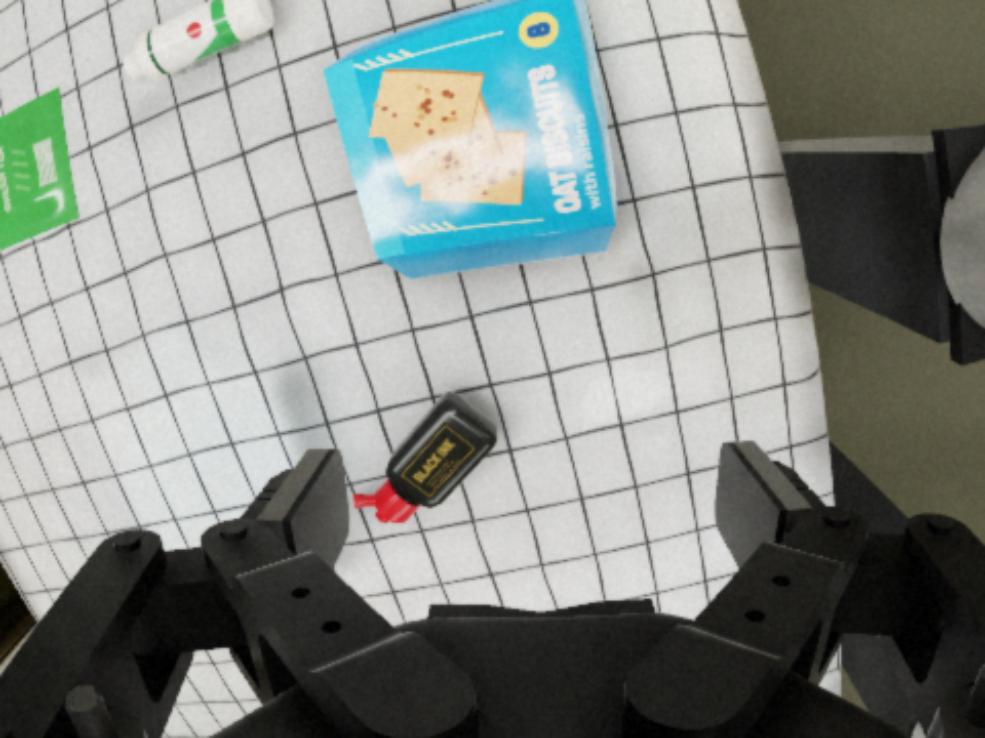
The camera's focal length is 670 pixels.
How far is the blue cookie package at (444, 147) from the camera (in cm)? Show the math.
Actual size ≈ 14.2 cm
Endpoints: (351, 168), (605, 112)
Apparent size = √((605 - 351)² + (168 - 112)²) = 260 px
Distance from the camera = focal length · actual size / apparent size = 670 · 14.2 / 260 = 36.6 cm
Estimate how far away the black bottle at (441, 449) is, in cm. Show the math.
Actual size ≈ 7.6 cm
Endpoints: (399, 495), (478, 410)
Apparent size = √((478 - 399)² + (495 - 410)²) = 116 px
Distance from the camera = focal length · actual size / apparent size = 670 · 7.6 / 116 = 43.9 cm
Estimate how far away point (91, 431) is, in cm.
44.0
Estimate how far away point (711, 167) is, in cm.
39.6
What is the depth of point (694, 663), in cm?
6.2
